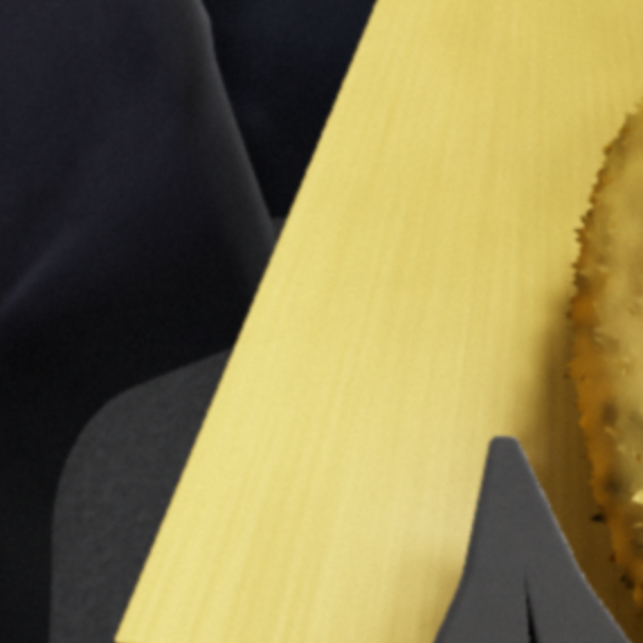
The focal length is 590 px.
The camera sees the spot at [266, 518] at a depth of 17.0cm.
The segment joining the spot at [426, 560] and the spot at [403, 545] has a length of 0.7cm.
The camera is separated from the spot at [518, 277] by 19.4cm.
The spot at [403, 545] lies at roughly 15.8cm from the camera.
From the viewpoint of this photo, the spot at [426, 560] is 15.5cm away.
